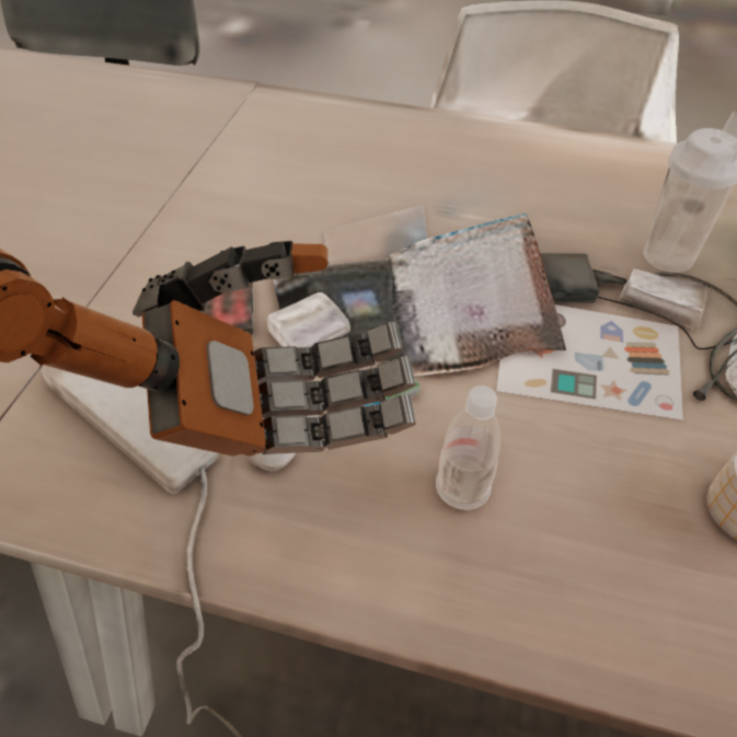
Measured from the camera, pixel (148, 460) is 926mm away.
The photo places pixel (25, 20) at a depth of 1830mm.
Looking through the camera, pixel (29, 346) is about 552mm away.
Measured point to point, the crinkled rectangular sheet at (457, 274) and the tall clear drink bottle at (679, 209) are 310mm apart.
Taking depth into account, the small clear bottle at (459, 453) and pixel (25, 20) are 1630mm apart.
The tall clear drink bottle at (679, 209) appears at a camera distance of 1116mm.
